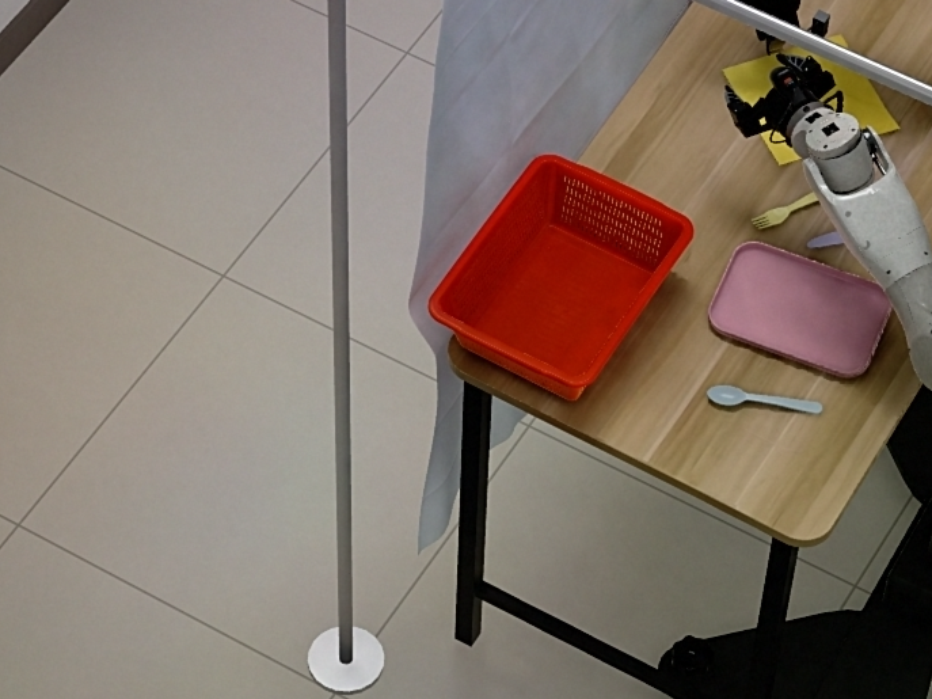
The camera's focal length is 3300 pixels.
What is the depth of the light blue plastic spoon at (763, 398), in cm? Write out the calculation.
Physical span ≈ 15.9 cm
Edges: (706, 393), (822, 404)
Apparent span = √((822 - 706)² + (404 - 393)²) = 117 px
Depth = focal length × physical span / apparent span = 3300 × 15.9 / 117 = 448.5 cm
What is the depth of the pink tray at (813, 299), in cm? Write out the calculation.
Physical span ≈ 23.9 cm
Edges: (720, 280), (880, 337)
Apparent span = √((880 - 720)² + (337 - 280)²) = 170 px
Depth = focal length × physical span / apparent span = 3300 × 23.9 / 170 = 463.9 cm
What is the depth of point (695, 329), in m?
4.61
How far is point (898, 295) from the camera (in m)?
4.41
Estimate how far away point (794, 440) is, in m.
4.50
